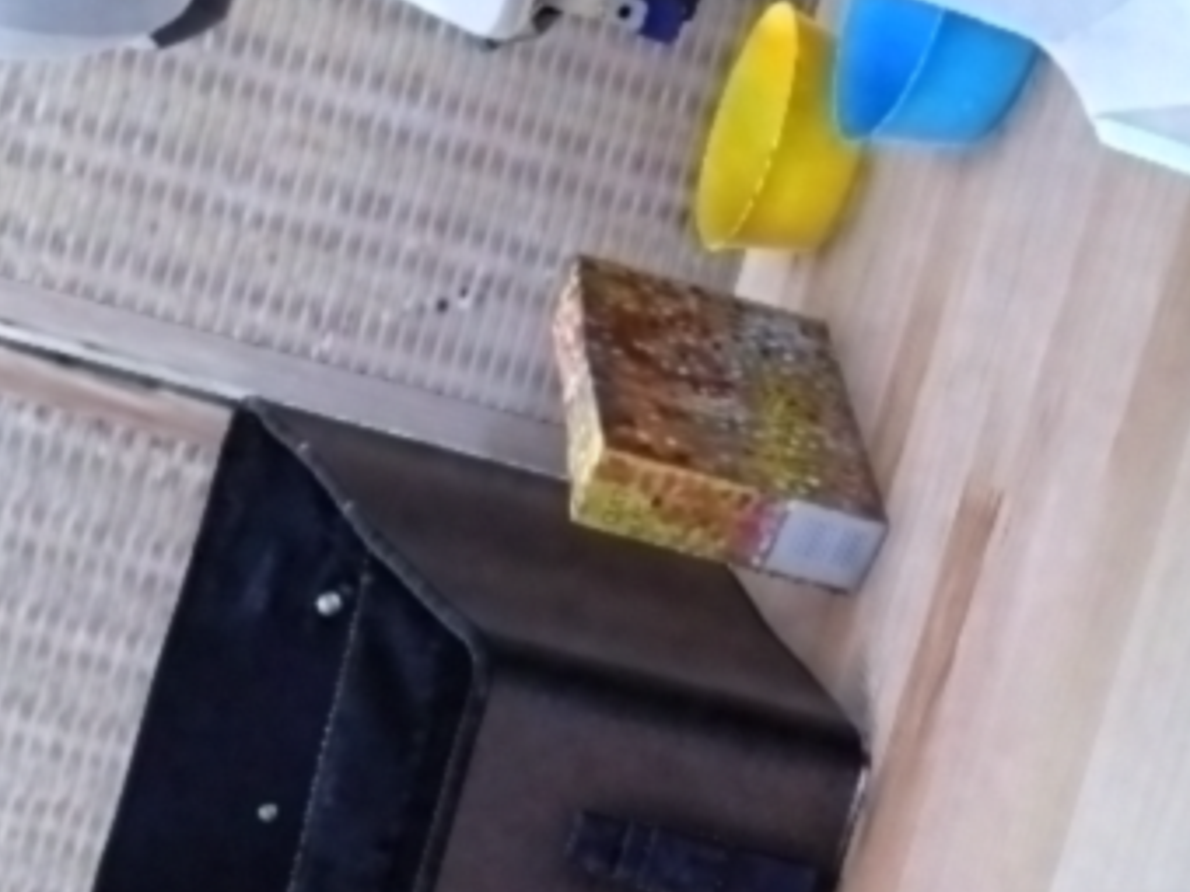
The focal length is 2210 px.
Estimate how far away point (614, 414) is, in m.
0.833
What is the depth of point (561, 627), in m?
0.816
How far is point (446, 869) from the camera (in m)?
0.759
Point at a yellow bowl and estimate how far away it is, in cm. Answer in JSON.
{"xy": [778, 194], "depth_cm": 96.0}
